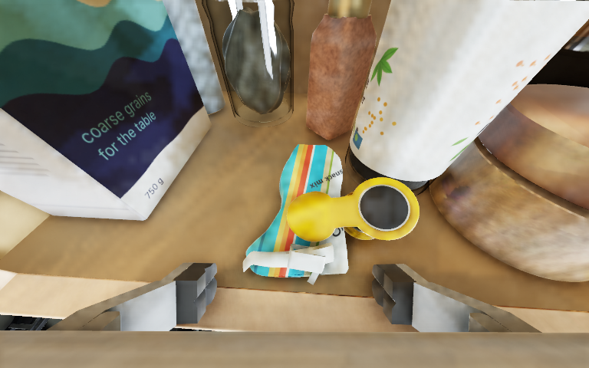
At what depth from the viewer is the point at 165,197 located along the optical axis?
0.466ft

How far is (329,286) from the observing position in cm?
10.1

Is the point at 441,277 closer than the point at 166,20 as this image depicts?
Yes

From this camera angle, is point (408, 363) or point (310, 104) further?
point (310, 104)

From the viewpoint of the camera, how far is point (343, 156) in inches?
6.99

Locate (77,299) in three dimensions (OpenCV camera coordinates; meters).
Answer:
(-0.118, 0.063, 0.093)

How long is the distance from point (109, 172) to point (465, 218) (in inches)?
8.94

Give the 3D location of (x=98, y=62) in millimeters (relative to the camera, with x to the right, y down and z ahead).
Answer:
(-107, -66, 93)

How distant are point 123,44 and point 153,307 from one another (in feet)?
0.488

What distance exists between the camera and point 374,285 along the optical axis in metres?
0.083

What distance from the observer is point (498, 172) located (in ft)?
0.310

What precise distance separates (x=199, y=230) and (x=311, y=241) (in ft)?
0.266

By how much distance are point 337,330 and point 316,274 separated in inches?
1.03

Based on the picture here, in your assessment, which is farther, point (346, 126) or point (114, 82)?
point (346, 126)

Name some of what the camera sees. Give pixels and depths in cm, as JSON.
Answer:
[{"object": "pink salt bottle", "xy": [333, 56], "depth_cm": 13.9}, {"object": "glass jar", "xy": [250, 74], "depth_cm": 16.3}]

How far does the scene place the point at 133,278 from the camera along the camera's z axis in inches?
4.04

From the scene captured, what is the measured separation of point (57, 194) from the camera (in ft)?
0.346

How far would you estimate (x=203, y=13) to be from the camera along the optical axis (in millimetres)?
214
